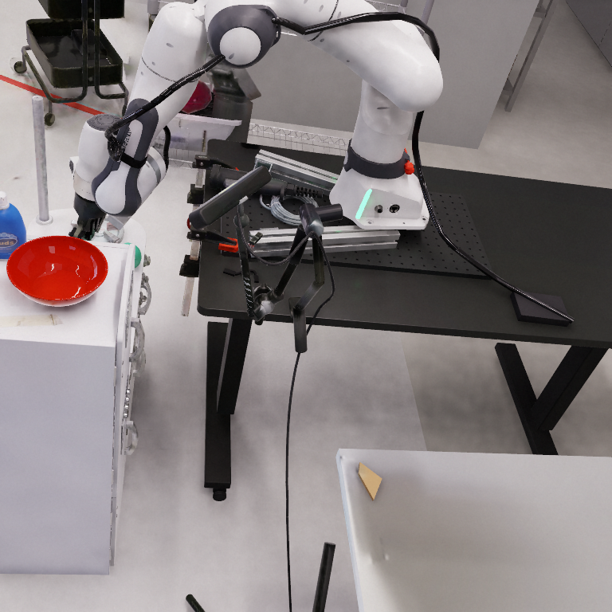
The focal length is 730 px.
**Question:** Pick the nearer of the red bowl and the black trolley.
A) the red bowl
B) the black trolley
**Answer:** A

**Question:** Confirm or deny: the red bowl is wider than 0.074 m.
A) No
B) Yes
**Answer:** B

